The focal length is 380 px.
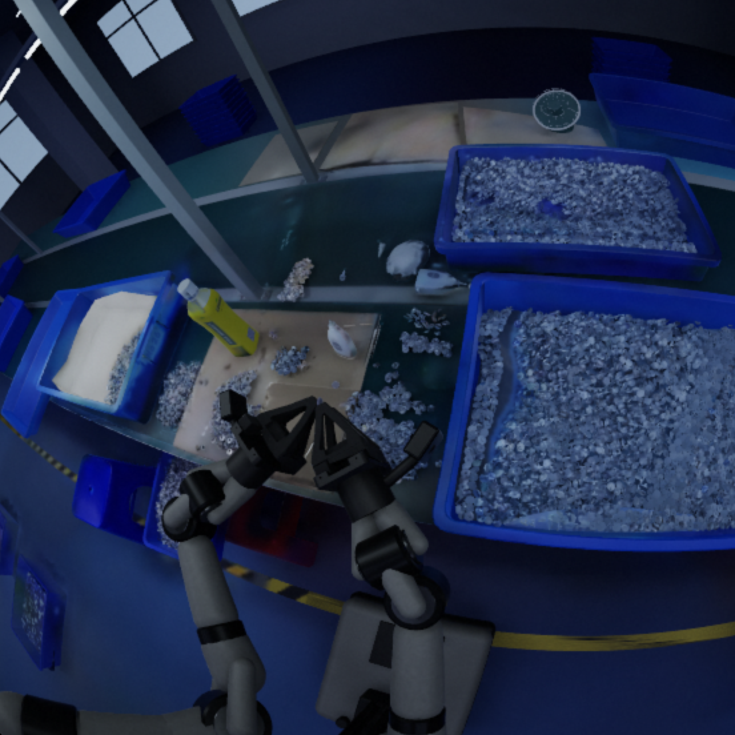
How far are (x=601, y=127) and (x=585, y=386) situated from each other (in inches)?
35.33

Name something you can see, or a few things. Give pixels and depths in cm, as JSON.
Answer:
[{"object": "blue crate", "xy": [586, 254], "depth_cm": 58.8}]

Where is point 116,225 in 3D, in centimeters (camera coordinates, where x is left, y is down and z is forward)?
(126.3, -68.0, 150.6)

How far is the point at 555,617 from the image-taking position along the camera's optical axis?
0.957 metres

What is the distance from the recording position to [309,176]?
3.401 ft

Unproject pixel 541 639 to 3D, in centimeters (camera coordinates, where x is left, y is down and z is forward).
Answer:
(-55.6, 91.8, 93.7)

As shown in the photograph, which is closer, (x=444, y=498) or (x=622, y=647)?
(x=444, y=498)

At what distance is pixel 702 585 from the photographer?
2.594 feet

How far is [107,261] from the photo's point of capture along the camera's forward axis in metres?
1.350

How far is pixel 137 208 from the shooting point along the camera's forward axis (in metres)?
1.499

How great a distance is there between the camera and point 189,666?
1204 millimetres

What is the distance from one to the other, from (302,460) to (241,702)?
33.0cm

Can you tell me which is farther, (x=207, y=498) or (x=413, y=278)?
(x=413, y=278)

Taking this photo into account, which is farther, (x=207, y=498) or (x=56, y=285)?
(x=56, y=285)

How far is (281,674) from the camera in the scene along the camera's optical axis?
1116 millimetres

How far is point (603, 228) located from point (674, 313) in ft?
0.777

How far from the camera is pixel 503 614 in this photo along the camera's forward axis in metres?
1.021

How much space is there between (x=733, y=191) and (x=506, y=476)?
1020 millimetres
